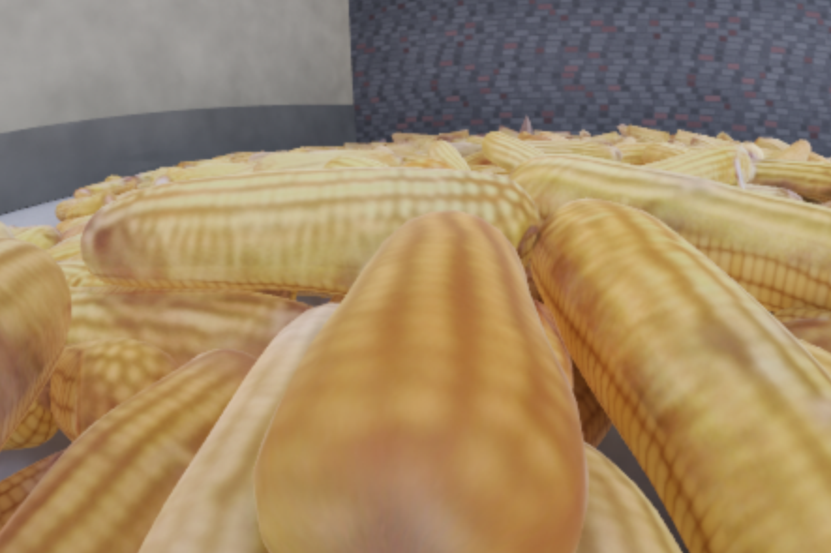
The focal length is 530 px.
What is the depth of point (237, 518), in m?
0.070
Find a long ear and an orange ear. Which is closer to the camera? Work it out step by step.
Long ear: at (760, 499), depth: about 7.4 cm
Orange ear: at (466, 420), depth: about 5.3 cm
Comparison: 5.3 < 7.4
Answer: orange ear
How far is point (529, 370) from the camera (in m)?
0.064
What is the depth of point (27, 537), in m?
0.067
